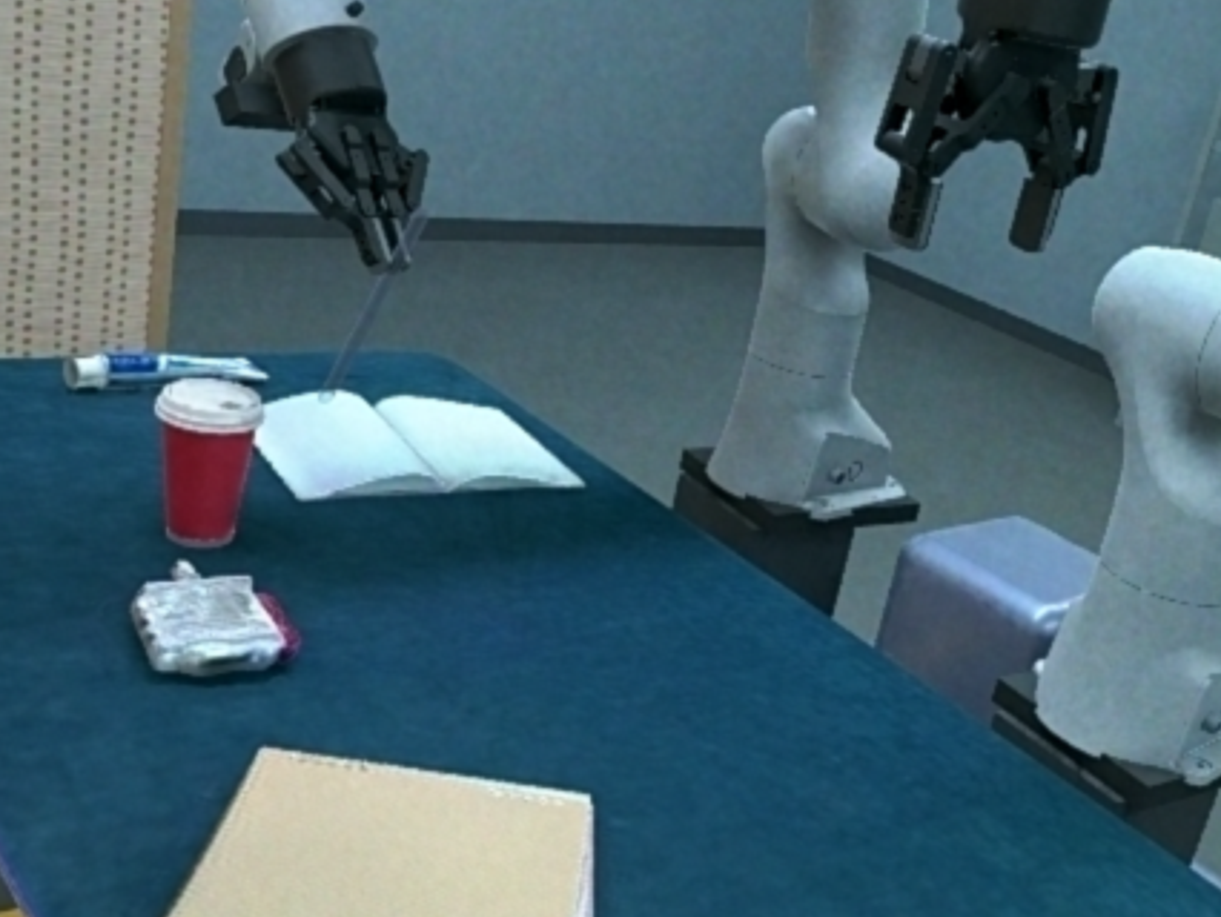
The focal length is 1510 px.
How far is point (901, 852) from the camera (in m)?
1.04
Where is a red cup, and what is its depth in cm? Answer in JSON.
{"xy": [193, 485], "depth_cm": 119.4}
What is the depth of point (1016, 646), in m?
1.43
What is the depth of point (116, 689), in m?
1.01
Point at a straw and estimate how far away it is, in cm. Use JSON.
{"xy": [342, 365], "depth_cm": 116.3}
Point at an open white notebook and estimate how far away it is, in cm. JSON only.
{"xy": [333, 459], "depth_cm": 141.1}
